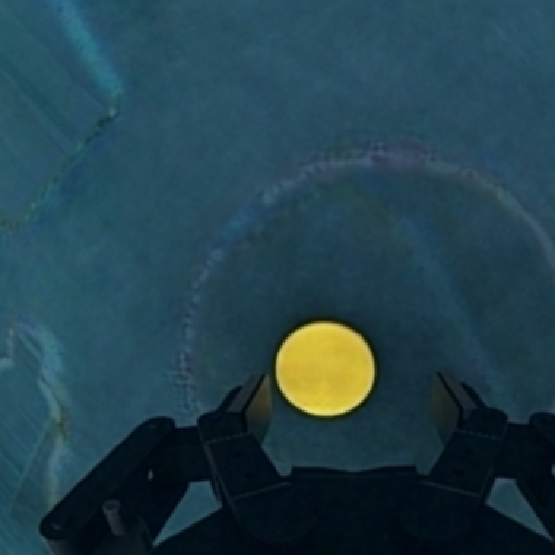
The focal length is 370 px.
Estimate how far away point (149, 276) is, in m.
0.17
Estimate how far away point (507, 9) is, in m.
0.13
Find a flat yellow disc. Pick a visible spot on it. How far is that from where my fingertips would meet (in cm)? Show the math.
Where the fingertips would meet: pixel (351, 395), depth ~ 15.3 cm
Flat yellow disc: pixel (310, 364), depth ~ 17.7 cm
Forward = object depth - fingertip depth = 17.7 - 15.3 = 2.4 cm
Right of the fingertips ~ -1.9 cm
Down from the fingertips ~ -1.1 cm
Total distance = sqrt(forward**2 + right**2 + down**2) = sqrt(2.4**2 + (-1.9)**2 + (-1.1)**2) = 3.3 cm
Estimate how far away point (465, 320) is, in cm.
17.6
